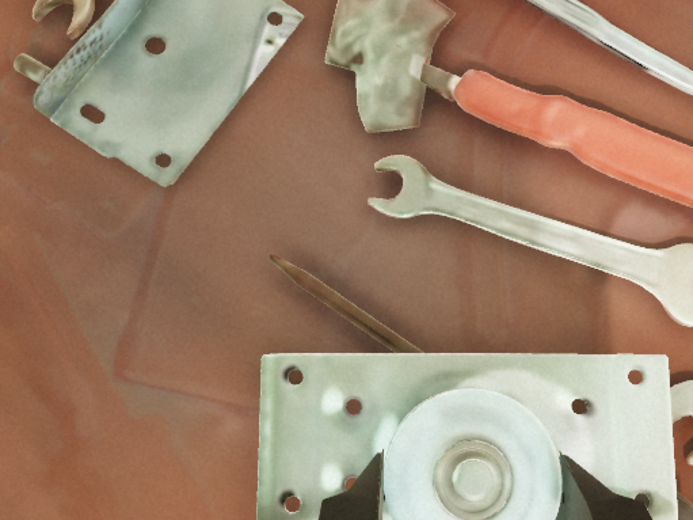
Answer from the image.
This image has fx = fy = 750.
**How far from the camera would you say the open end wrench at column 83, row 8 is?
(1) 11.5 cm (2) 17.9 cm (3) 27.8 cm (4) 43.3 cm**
3

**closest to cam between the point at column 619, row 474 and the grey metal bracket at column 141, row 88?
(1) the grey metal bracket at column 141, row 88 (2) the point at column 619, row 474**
2

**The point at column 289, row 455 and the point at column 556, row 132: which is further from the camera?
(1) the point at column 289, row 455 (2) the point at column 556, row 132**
2

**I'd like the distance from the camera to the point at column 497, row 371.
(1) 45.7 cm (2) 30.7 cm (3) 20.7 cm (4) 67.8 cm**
3

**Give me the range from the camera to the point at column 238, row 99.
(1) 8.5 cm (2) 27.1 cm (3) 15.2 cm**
2

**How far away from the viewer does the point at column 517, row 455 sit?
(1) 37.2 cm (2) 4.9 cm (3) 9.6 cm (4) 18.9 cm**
4

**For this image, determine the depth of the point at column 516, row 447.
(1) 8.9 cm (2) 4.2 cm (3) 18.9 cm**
3

